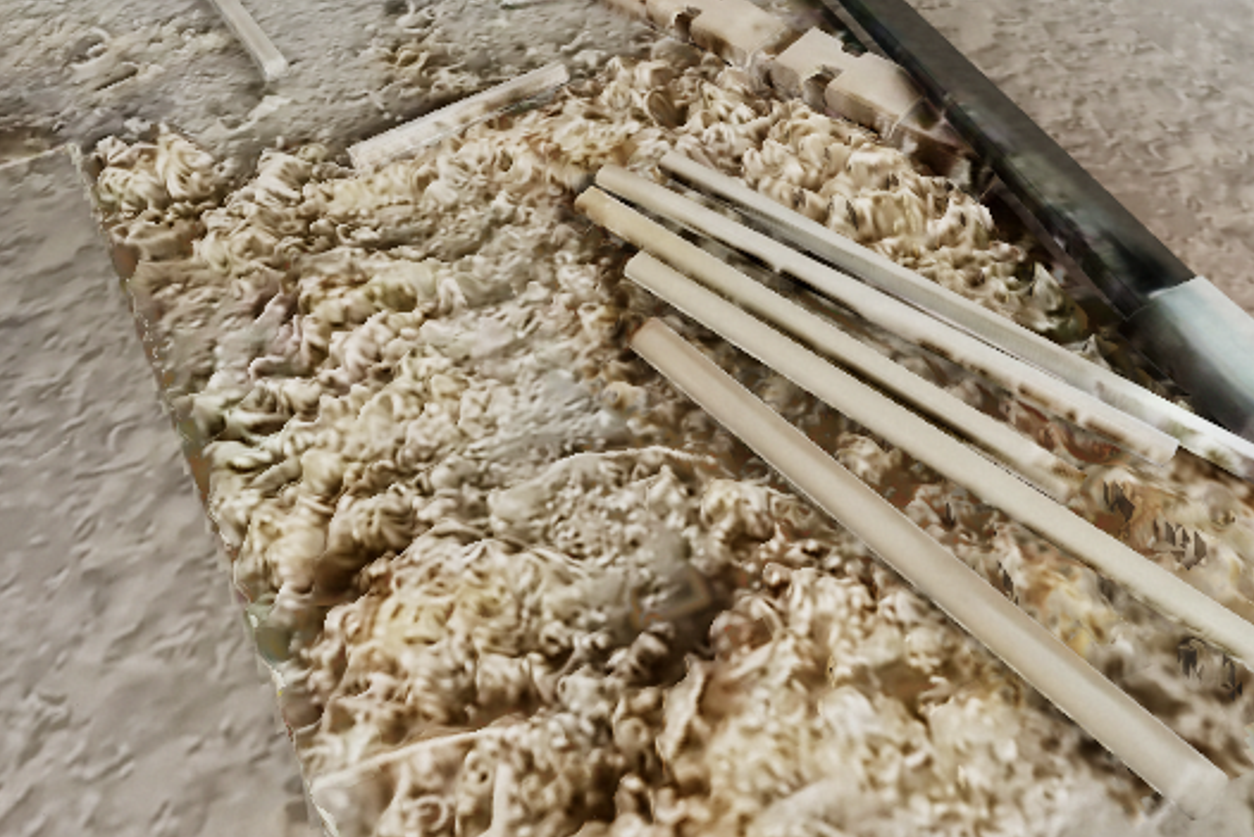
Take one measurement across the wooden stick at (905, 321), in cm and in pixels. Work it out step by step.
Physical size: about 19.0 cm
Edges: (600, 169), (1172, 455)
Apparent size = sqrt((1172 - 600)^2 + (455 - 169)^2) = 640 px
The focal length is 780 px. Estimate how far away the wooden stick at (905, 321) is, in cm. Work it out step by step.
Depth = focal length * physical size / apparent size = 780 * 19.0 / 640 = 23.2 cm
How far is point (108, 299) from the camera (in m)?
0.27
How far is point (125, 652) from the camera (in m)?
0.20
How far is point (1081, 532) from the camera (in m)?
0.20
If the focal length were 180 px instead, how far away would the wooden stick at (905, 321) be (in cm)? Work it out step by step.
Depth = focal length * physical size / apparent size = 180 * 19.0 / 640 = 5.3 cm
